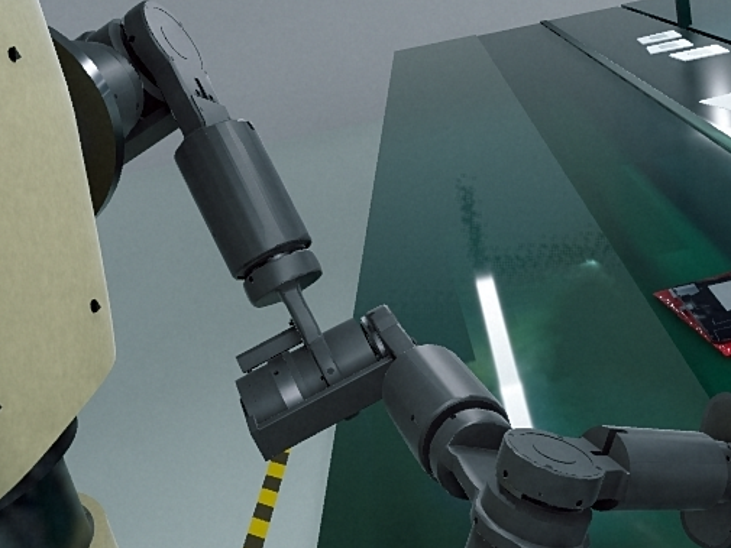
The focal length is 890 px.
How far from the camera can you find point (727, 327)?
3.215 ft

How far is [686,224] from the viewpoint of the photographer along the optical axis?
131.5 centimetres

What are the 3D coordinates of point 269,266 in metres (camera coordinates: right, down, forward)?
(-0.075, -0.006, 0.724)

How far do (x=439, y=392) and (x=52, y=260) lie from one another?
0.815 feet

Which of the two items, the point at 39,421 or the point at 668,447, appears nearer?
the point at 39,421

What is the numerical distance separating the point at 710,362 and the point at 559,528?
21.77 inches

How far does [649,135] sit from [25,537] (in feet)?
5.283

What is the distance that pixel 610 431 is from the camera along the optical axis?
1.631ft

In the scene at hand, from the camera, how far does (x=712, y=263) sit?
1165 mm

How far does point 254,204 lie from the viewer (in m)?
0.730

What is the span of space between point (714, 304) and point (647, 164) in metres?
0.660

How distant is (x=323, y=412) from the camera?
69.2 centimetres

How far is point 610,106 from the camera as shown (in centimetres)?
215.3

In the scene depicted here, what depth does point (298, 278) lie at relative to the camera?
0.728m

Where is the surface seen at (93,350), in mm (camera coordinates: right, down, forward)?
(-147, 41, 509)

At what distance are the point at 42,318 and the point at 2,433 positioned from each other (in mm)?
64

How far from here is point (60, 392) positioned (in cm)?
47.0

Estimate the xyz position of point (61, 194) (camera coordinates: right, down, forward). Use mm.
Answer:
(-162, -43, 496)

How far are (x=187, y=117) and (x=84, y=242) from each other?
26.3 centimetres
